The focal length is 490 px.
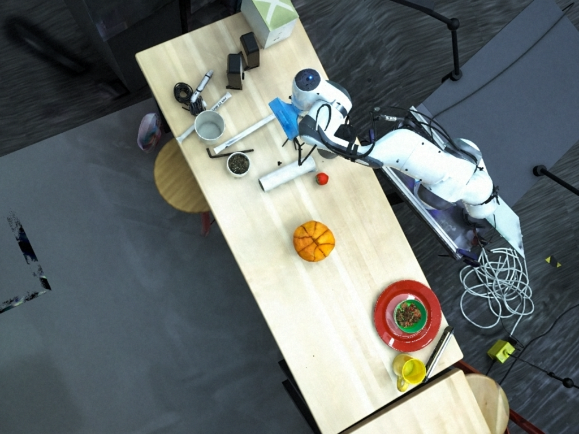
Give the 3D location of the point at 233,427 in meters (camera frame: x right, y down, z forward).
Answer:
(-0.297, 1.113, 2.598)

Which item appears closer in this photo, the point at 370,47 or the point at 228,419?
the point at 228,419

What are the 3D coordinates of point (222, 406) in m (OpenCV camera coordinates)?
(-0.354, 1.003, 2.597)

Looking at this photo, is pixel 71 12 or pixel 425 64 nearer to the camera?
pixel 71 12

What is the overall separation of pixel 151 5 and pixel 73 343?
1680 millimetres

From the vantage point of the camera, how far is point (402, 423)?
5.811ft

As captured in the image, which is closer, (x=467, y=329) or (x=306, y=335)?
(x=306, y=335)

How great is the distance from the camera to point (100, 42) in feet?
7.27

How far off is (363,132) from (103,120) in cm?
143.7

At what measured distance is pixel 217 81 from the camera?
1.74 metres

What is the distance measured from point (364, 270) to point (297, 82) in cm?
76.1

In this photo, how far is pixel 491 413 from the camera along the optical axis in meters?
2.16

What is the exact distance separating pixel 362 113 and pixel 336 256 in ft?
4.37

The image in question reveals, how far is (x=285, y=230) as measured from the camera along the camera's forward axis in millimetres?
1744

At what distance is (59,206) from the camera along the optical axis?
8.354ft

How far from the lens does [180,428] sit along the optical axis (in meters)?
2.56

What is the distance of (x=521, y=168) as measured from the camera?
211.3 centimetres

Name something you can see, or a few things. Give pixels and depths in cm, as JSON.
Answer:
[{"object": "dark speaker", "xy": [237, 68], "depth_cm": 158.2}, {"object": "white plant pot", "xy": [233, 163], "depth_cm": 168.9}, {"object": "yellow mug", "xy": [401, 362], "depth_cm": 171.0}, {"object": "long white strip", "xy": [218, 149], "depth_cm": 170.1}]
